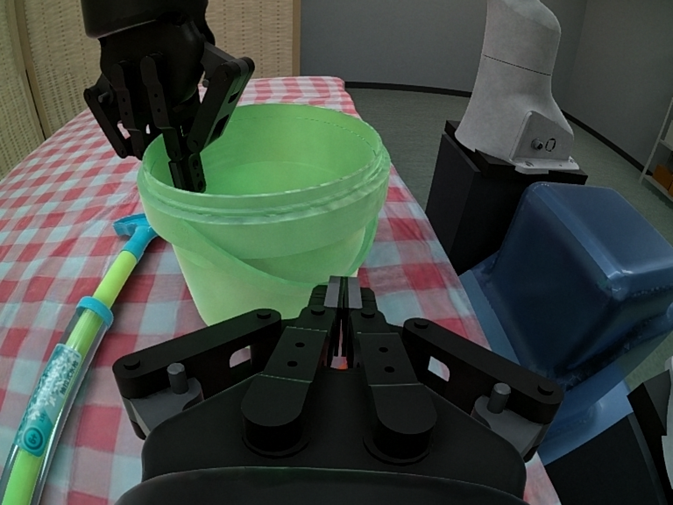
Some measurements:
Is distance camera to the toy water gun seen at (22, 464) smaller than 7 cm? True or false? false
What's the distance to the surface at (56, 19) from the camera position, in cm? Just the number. 61.0
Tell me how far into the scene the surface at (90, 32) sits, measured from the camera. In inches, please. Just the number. 4.5
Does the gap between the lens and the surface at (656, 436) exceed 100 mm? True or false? true
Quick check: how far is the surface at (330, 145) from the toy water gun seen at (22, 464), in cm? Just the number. 29.6
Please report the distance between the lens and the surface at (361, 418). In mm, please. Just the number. 68
